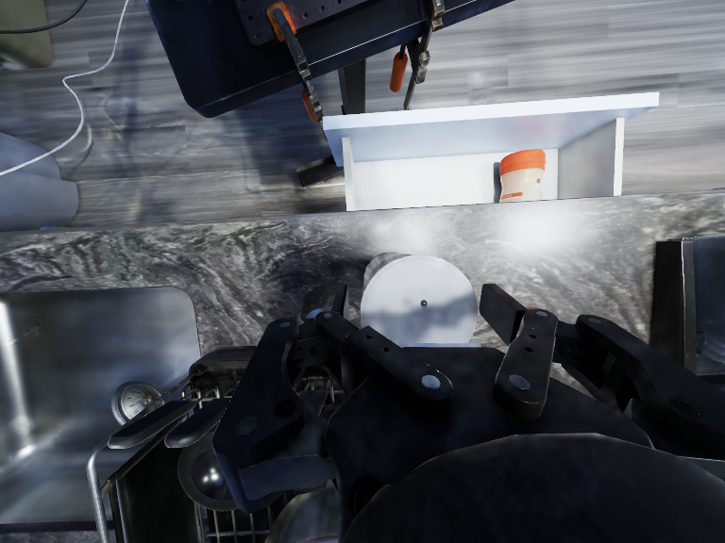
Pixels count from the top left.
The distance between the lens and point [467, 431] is 6.2 cm.
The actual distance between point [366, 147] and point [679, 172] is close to 167.0 cm.
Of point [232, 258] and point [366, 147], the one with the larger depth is point [366, 147].
